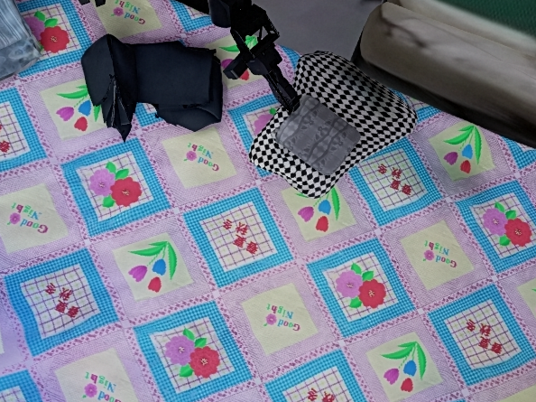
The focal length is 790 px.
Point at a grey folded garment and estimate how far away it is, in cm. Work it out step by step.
Location: (323, 148)
Opposite edges: (289, 115), (346, 157)
Size in pixels = sqrt((346 - 289)^2 + (157 - 115)^2) = 71 px
Real size: about 18.2 cm
Depth = focal length * real size / size in pixels = 790 * 18.2 / 71 = 202.5 cm
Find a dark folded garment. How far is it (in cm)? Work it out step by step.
Location: (119, 88)
Opposite edges: (88, 92), (221, 71)
Size in pixels = sqrt((221 - 88)^2 + (92 - 71)^2) = 135 px
Real size: about 36.7 cm
Depth = focal length * real size / size in pixels = 790 * 36.7 / 135 = 214.8 cm
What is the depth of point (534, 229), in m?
2.250
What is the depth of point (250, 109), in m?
2.216
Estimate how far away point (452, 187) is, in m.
2.241
